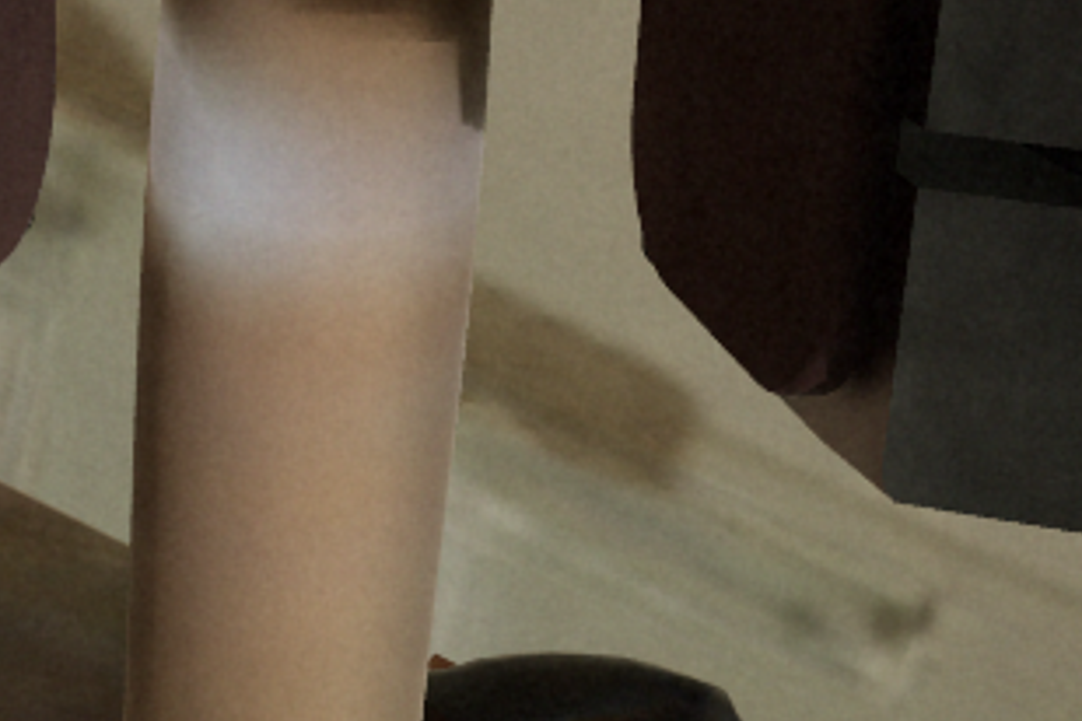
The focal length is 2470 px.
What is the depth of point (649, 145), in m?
0.137
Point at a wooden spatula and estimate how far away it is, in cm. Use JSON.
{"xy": [341, 386], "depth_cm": 14.3}
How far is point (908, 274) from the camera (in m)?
0.111
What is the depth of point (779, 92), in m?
0.118
